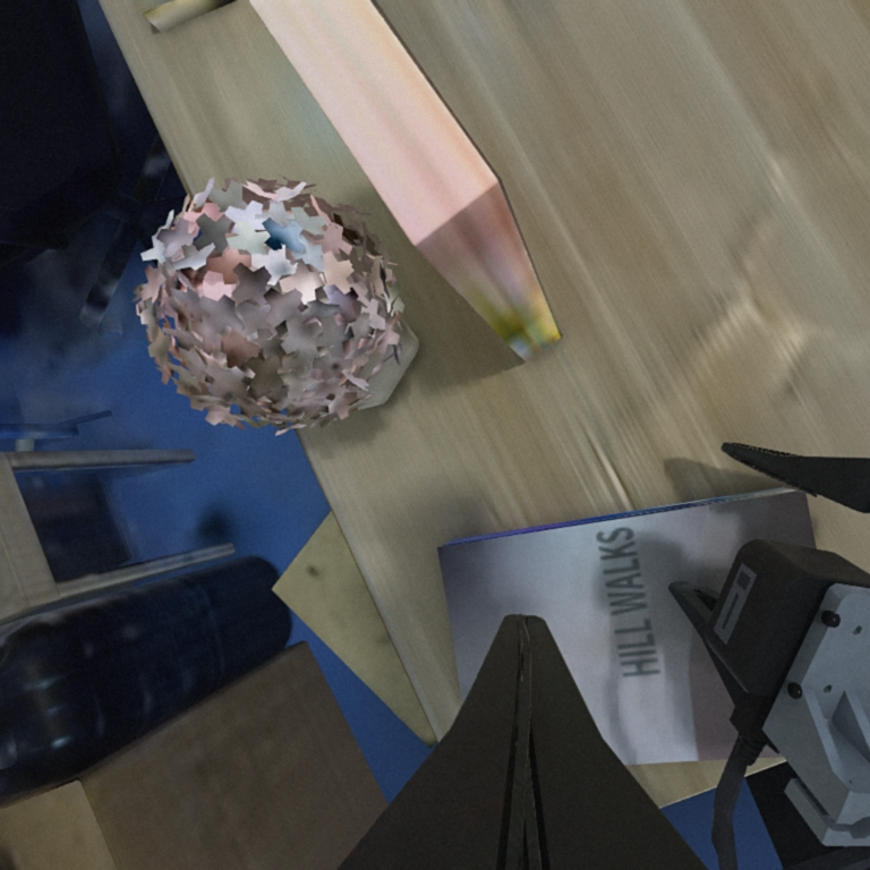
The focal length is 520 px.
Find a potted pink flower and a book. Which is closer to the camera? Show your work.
Potted pink flower: pixel (235, 296), depth ≈ 21.6 cm
Book: pixel (361, 94), depth ≈ 15.0 cm
Compare the depths: 15.0 < 21.6
Answer: book
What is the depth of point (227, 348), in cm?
22.1
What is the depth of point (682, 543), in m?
0.308
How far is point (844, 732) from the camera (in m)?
0.149
